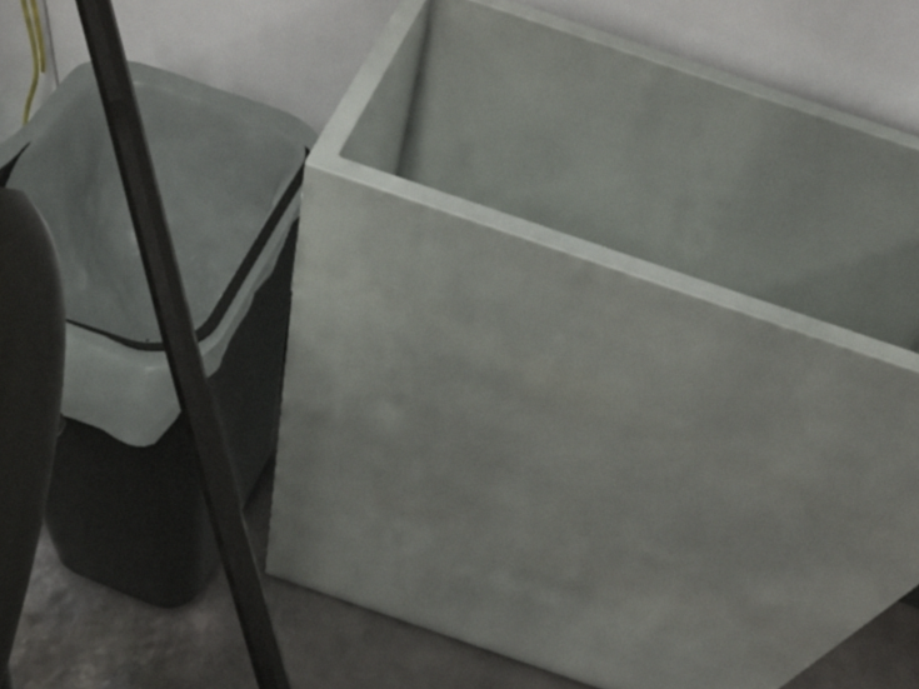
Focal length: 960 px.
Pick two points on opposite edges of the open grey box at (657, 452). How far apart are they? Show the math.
Real span ≈ 70.3 cm
Opposite edges: (581, 682), (779, 91)
Apparent span = √((779 - 581)² + (682 - 91)²) = 623 px
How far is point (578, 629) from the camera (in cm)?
113.8
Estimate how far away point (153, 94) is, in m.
0.960
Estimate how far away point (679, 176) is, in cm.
94.4
